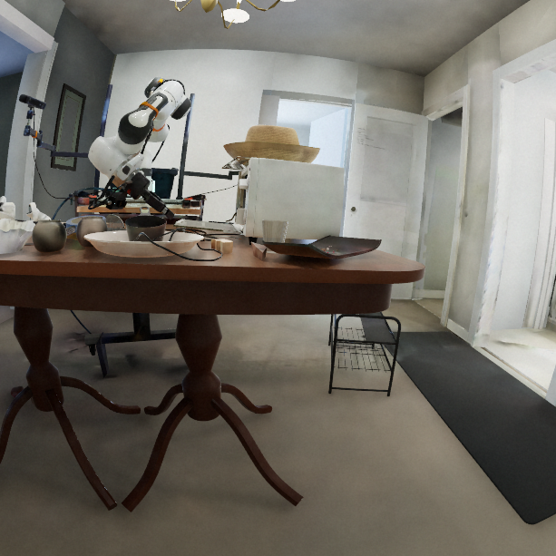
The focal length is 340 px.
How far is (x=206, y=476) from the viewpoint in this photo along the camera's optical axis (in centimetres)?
100.7

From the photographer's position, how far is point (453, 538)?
0.68 metres

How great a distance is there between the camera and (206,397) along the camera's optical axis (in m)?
1.00

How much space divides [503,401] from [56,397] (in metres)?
1.97

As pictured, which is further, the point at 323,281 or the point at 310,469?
the point at 310,469

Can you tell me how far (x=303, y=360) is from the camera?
1.99 metres

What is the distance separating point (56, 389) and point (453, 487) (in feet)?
4.59

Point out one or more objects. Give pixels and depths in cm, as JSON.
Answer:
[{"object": "black tray", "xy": [332, 248], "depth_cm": 70.9}, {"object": "shallow dish", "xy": [121, 245], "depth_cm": 47.5}, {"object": "white toaster oven", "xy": [270, 179], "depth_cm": 73.9}, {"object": "rounded container", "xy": [47, 229], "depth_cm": 49.4}]

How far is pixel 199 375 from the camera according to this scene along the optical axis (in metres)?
1.01

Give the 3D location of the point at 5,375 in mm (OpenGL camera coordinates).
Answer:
(-1525, -519, -1401)

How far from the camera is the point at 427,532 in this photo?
28.63 inches

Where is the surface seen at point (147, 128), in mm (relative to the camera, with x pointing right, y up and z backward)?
(-409, 439, -904)

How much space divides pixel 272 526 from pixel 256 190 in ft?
3.01

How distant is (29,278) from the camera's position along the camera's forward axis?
49.2 cm

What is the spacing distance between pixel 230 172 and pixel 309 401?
1.36m

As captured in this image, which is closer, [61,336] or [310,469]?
[310,469]

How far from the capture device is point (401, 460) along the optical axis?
1.08 m

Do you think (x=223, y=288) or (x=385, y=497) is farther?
(x=385, y=497)
